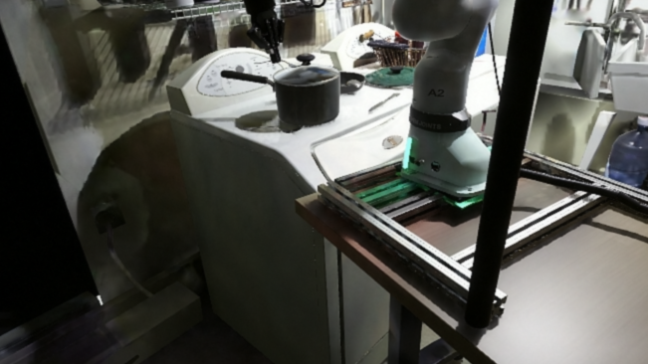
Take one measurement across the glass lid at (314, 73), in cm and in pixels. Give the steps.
True size ~ 18.8 cm
Endpoints: (272, 78), (339, 71)
Size in the image = sqrt((339 - 272)**2 + (78 - 71)**2) = 67 px
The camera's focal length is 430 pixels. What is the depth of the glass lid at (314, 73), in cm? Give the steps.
Distance from the camera = focal length * true size / size in the image = 430 * 18.8 / 67 = 120.7 cm
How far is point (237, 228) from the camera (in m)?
1.367
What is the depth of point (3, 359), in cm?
141.2
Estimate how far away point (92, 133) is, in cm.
142.7
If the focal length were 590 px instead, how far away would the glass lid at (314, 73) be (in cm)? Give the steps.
Distance from the camera = focal length * true size / size in the image = 590 * 18.8 / 67 = 165.6 cm
